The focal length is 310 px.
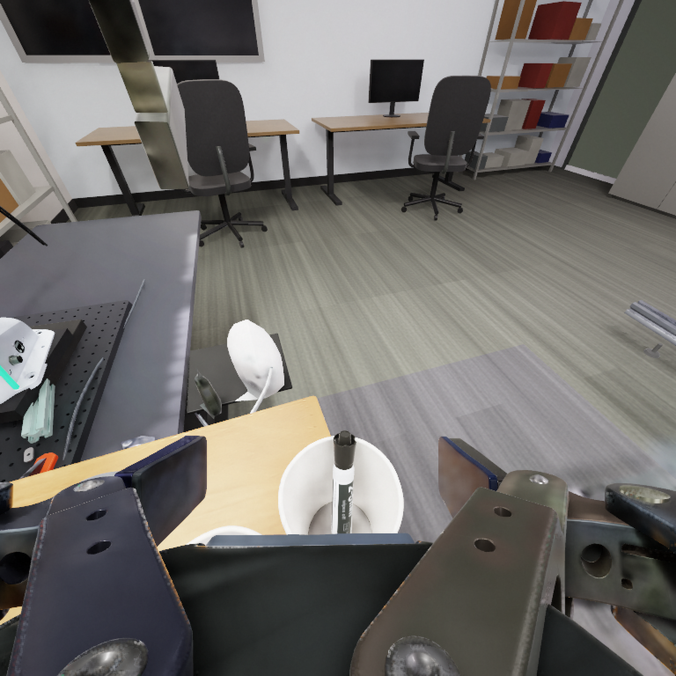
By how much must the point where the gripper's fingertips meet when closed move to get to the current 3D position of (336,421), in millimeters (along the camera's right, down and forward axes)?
(-1, 328, 1254)

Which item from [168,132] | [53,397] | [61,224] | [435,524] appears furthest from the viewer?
[61,224]

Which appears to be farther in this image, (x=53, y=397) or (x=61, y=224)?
(x=61, y=224)

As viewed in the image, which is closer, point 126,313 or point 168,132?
point 168,132

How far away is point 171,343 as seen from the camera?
67.3 cm

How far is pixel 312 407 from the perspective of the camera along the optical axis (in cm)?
40.3

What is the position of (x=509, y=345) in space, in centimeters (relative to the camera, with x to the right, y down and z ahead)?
(97.5, 4.3, 174.2)

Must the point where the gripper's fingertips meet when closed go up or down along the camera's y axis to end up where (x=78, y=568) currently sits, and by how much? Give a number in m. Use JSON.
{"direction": "up", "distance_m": 0.021}

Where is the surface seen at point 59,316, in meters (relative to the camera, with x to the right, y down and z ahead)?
(-0.657, -0.051, 0.721)

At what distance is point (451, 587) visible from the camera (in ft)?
0.105

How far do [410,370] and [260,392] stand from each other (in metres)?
1.184

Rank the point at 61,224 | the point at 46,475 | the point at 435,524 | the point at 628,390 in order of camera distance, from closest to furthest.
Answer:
the point at 46,475, the point at 435,524, the point at 61,224, the point at 628,390

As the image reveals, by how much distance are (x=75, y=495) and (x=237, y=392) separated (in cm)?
53.2

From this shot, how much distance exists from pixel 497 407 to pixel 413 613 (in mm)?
1612

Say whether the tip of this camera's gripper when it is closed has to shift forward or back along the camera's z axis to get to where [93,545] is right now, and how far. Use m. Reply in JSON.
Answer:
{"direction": "back", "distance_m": 0.085}

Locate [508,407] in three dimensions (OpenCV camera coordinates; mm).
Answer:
(798, 324, 1433)

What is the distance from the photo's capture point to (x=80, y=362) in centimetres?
61.1

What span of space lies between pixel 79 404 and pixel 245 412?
0.920m

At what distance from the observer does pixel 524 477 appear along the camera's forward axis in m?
0.069

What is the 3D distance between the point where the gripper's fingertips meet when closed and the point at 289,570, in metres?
0.084

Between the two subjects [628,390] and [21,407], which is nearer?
[21,407]

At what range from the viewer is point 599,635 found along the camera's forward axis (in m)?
0.863

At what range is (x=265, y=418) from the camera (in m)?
0.392

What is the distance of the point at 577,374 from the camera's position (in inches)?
62.23

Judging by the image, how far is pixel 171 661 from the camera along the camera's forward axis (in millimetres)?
24

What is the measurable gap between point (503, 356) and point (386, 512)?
1.675m

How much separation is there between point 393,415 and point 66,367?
3.807ft
